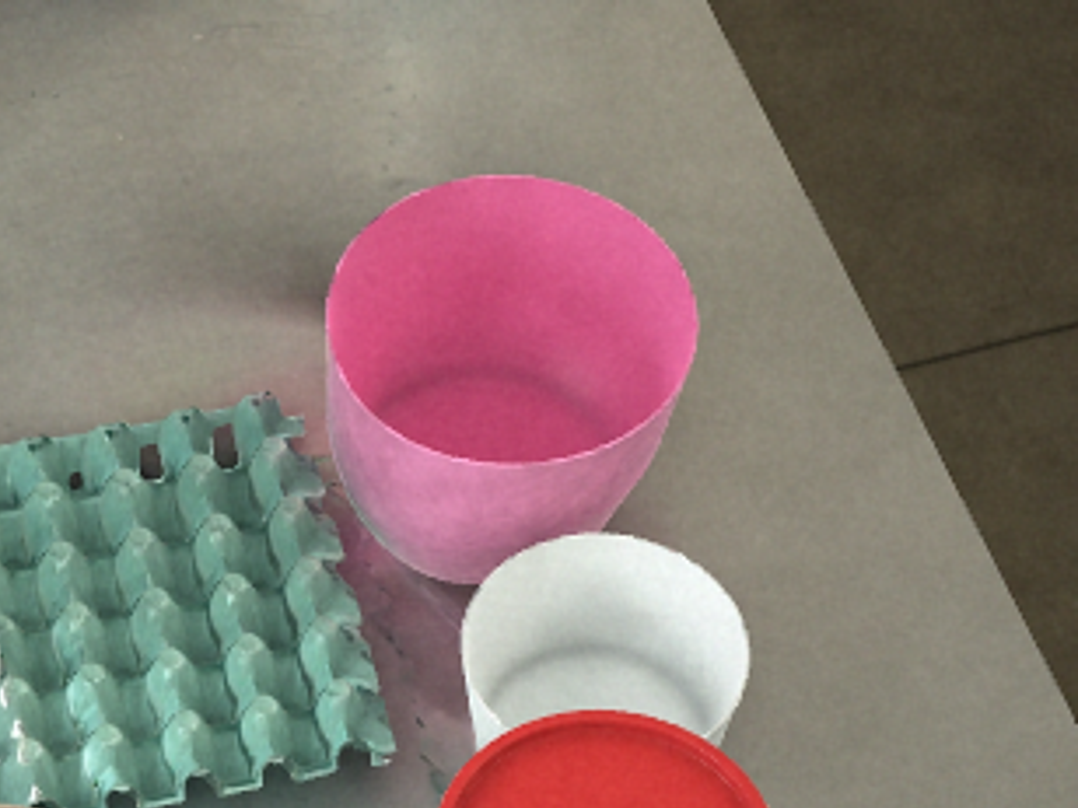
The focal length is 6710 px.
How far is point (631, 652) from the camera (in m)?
4.098
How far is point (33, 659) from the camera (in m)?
4.074
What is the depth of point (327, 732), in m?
4.033
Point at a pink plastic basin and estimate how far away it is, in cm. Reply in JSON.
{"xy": [575, 355], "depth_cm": 419.4}
